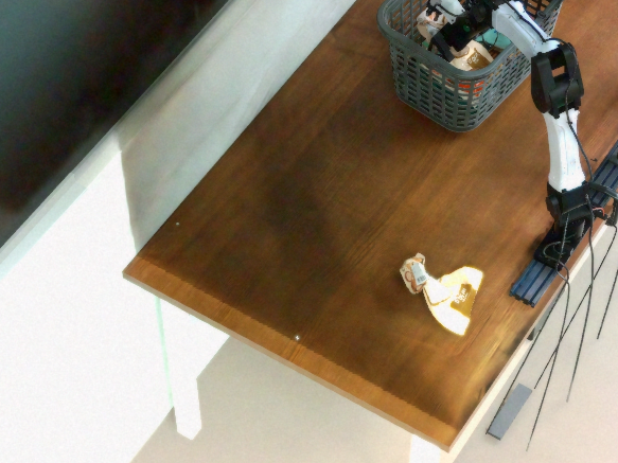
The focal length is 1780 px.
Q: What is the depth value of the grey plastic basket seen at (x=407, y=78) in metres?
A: 4.01 metres from the camera.
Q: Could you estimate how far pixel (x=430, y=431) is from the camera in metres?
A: It's 3.63 metres away.
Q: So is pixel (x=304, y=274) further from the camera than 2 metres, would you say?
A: Yes
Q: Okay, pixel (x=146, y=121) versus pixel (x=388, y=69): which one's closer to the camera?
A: Pixel (x=146, y=121) is nearer.
